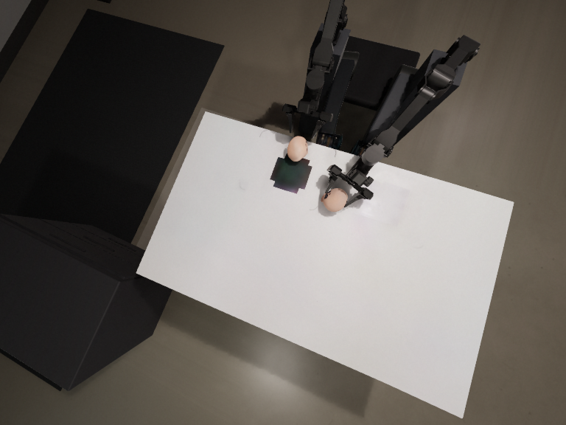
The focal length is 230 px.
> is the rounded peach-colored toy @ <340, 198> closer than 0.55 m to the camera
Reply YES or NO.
NO
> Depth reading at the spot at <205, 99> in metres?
1.83
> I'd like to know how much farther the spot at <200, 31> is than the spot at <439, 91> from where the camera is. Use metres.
1.16
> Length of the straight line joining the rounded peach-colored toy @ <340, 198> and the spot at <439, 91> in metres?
0.44
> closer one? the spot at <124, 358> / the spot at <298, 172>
spot at <298, 172>
